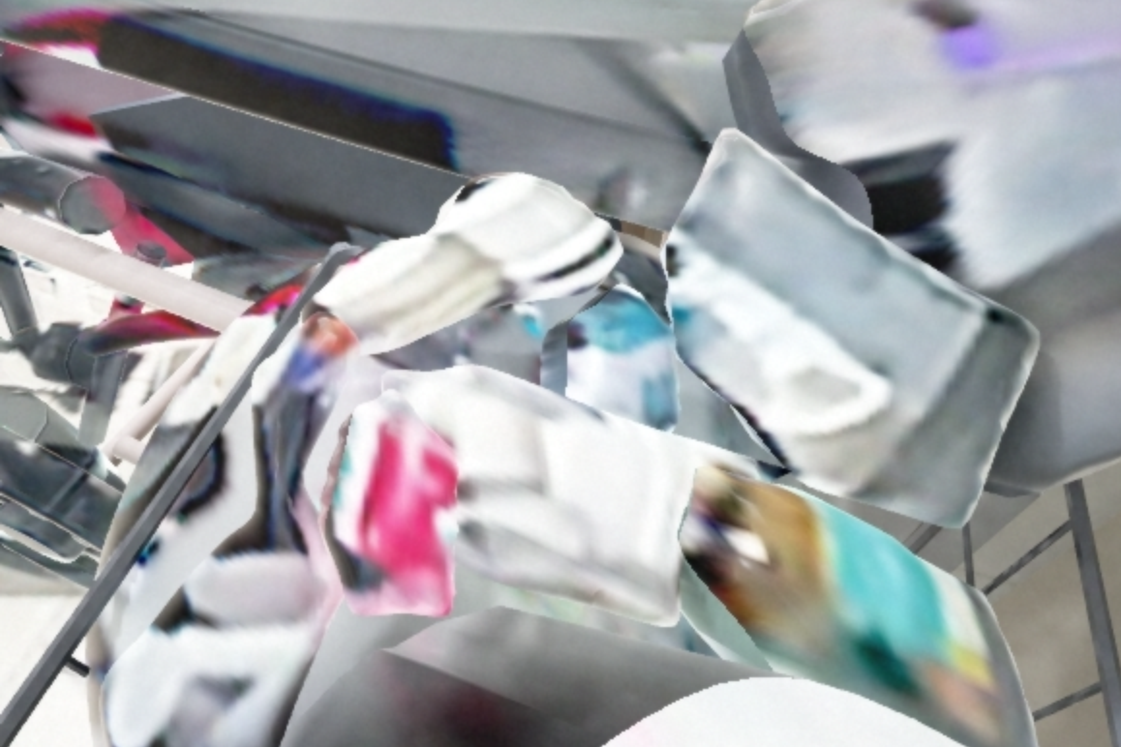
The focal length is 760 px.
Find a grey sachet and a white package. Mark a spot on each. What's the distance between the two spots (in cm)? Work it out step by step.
Grey sachet: pixel (928, 388), depth ≈ 15.5 cm
White package: pixel (529, 477), depth ≈ 13.7 cm
Gap across the image ≈ 8.1 cm
Depth gap = 15.5 − 13.7 = 1.8 cm
Distance = √(gap across the image² + depth gap²) = √(8.1² + 1.8²) = 8.3 cm
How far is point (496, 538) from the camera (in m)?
0.13
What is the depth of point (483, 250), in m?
0.18
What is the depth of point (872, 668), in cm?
11.4
